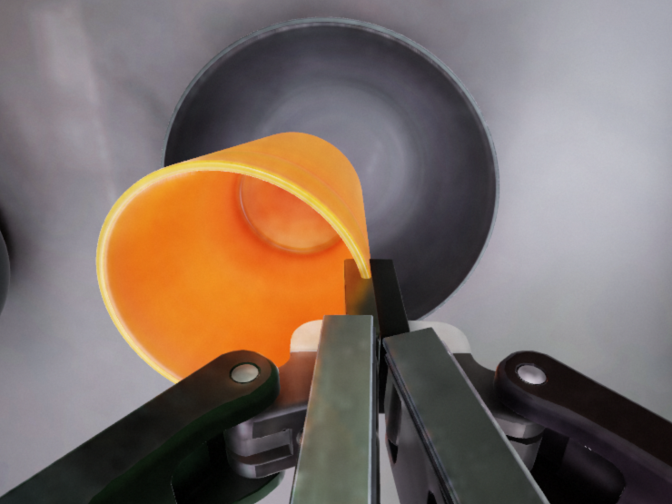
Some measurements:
Of point 435,192 and point 170,237, the shallower in depth is point 170,237.
Of point 459,106 and point 559,469, the shallower in depth is point 559,469.
Of point 243,134 and point 1,191, the shallower in depth is point 243,134.
The depth of point 55,179 is 32.1 cm.
The distance separating point 55,179 and point 459,106 is roughly 26.4 cm.
Taking depth into account, point 243,134 and point 559,469 are 24.4 cm apart.
